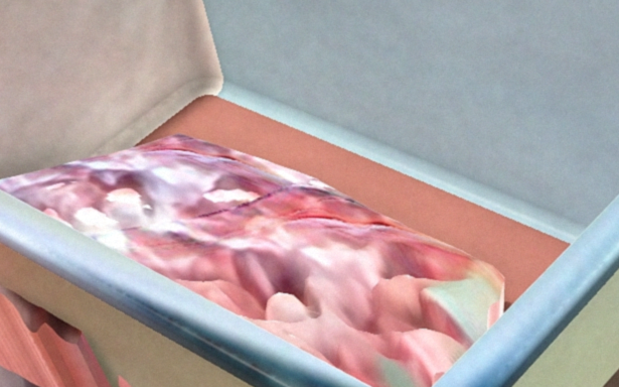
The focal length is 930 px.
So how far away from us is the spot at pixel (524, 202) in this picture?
around 13.4 inches
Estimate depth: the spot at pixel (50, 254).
around 8.3 inches
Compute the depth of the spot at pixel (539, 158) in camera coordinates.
around 12.8 inches
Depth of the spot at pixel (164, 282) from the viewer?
around 7.9 inches
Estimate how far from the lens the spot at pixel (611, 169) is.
around 12.1 inches
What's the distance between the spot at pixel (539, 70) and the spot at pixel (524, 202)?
around 2.1 inches
